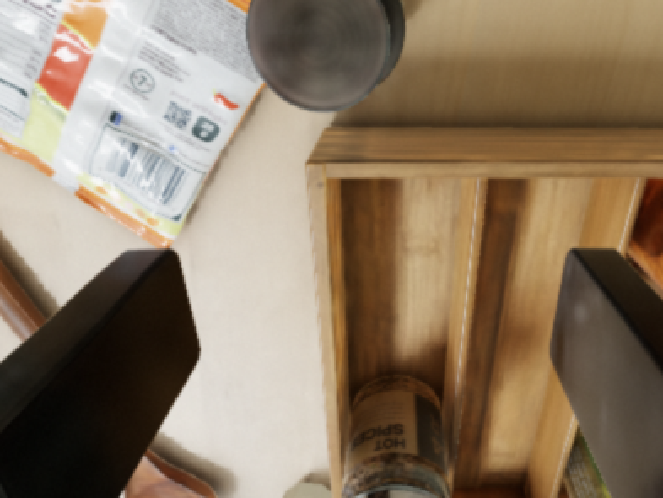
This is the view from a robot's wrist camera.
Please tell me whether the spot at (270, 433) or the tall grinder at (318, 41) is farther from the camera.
Looks like the spot at (270, 433).
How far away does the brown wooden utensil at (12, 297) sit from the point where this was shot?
Close to 28.6 centimetres.
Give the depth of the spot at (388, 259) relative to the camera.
Close to 24.4 centimetres.
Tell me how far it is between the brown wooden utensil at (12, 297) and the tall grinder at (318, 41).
roughly 28.5 centimetres
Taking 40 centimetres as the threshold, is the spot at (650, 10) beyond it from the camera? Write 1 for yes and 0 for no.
0
